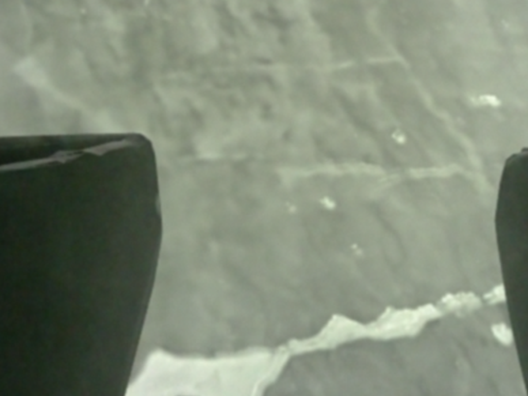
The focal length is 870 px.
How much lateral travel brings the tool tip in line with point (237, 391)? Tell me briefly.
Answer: 2.4 cm left or so.
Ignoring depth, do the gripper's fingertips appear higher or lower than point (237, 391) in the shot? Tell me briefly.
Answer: The gripper's fingertips are higher in the shot.
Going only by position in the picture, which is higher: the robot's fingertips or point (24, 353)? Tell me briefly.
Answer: In the picture, the robot's fingertips appear higher than point (24, 353).
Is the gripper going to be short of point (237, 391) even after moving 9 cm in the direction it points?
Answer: Nope
